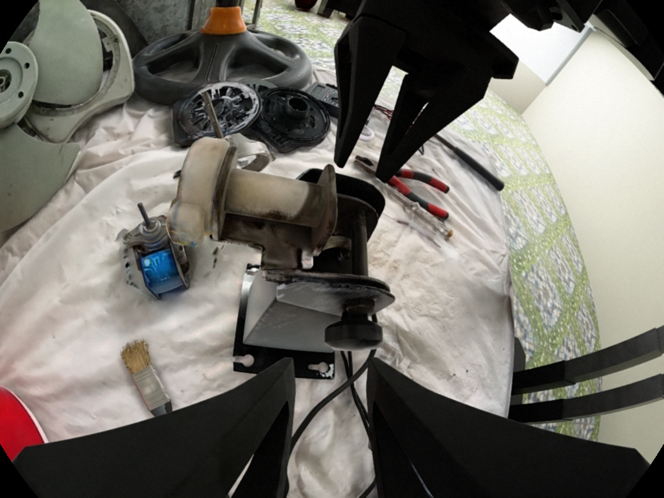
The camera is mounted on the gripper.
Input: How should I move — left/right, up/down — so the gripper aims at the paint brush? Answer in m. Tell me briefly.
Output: It needs 0.172 m left and 0.076 m down.
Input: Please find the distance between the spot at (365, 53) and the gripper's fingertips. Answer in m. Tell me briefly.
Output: The fingertips are 0.123 m from the spot at (365, 53).
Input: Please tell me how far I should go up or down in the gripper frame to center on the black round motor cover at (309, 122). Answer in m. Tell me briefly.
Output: Around 0.172 m up, I think.
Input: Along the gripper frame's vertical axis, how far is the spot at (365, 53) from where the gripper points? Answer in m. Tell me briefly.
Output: Shift 0.118 m up.
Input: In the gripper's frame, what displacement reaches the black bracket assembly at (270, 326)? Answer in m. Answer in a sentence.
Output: Move the gripper 0.041 m left, 0.029 m down and 0.086 m forward.
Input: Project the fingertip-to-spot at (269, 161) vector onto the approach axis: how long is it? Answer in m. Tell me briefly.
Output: Roughly 0.216 m.
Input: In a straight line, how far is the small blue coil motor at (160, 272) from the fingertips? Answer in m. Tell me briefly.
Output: It's 0.189 m.
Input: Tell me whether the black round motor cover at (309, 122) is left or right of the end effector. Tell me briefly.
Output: Left.
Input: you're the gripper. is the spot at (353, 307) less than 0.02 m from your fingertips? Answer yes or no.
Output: no
